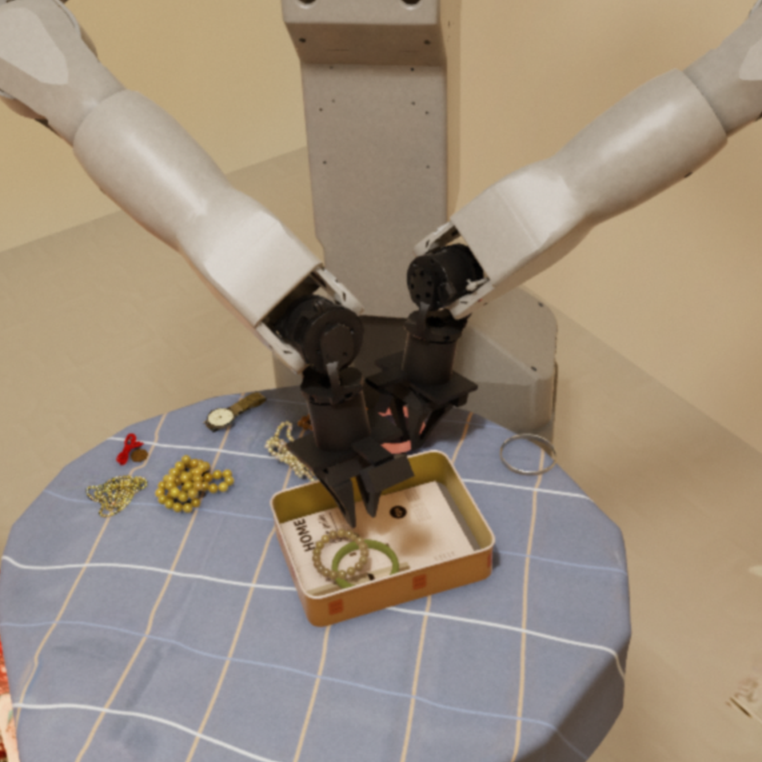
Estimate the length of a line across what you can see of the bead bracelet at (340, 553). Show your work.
True size ≈ 5.9 cm
Opposite edges: (316, 568), (364, 540)
Size in the image = sqrt((364 - 316)^2 + (568 - 540)^2) = 56 px
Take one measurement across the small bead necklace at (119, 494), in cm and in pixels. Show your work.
True size ≈ 6.0 cm
Opposite edges: (97, 502), (147, 485)
Size in the image = sqrt((147 - 97)^2 + (502 - 485)^2) = 53 px
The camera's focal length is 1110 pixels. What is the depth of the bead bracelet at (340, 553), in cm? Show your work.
Depth = focal length * true size / size in the image = 1110 * 5.9 / 56 = 116.9 cm
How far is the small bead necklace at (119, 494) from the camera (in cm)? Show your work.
Depth = focal length * true size / size in the image = 1110 * 6.0 / 53 = 125.7 cm
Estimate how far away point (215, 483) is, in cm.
129.2
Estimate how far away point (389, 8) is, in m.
1.25
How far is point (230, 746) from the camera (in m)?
1.01
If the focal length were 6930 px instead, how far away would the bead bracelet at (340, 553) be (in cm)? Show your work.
Depth = focal length * true size / size in the image = 6930 * 5.9 / 56 = 730.1 cm
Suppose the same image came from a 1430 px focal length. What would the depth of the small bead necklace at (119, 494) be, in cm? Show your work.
Depth = focal length * true size / size in the image = 1430 * 6.0 / 53 = 161.9 cm
